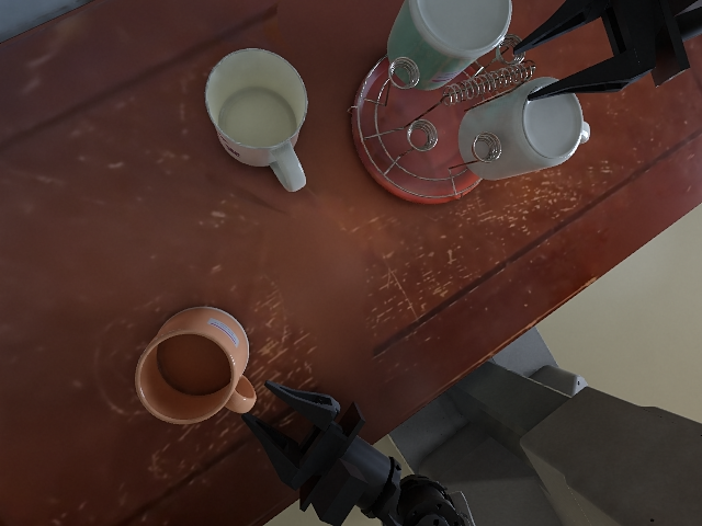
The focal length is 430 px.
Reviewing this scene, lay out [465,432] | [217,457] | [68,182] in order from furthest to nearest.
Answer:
[465,432], [217,457], [68,182]

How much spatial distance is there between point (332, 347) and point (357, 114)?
27.0cm

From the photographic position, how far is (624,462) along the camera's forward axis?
0.576 m

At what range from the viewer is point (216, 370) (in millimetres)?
463

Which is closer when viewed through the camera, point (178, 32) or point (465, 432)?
point (178, 32)

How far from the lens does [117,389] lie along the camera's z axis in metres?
0.449

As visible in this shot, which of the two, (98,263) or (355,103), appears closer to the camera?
(98,263)

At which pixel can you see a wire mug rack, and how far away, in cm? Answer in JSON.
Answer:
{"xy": [422, 164], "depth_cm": 51.3}

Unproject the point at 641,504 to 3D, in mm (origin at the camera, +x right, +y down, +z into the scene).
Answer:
(349, 291, 514)

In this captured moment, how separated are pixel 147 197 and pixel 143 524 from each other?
349mm

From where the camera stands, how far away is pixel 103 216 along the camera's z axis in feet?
1.457

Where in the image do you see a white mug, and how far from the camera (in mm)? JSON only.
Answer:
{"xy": [249, 82], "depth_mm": 449}

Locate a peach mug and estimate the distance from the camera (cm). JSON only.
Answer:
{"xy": [205, 363], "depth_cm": 46.1}

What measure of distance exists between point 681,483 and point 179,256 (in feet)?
2.104

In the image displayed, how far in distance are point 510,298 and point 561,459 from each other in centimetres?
29.2

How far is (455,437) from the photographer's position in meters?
1.114

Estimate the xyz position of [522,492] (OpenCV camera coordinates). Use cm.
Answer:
(37.9, 50.7, 94.1)

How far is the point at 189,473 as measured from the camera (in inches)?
18.31

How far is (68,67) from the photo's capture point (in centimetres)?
43.5

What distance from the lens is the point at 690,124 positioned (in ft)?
1.954
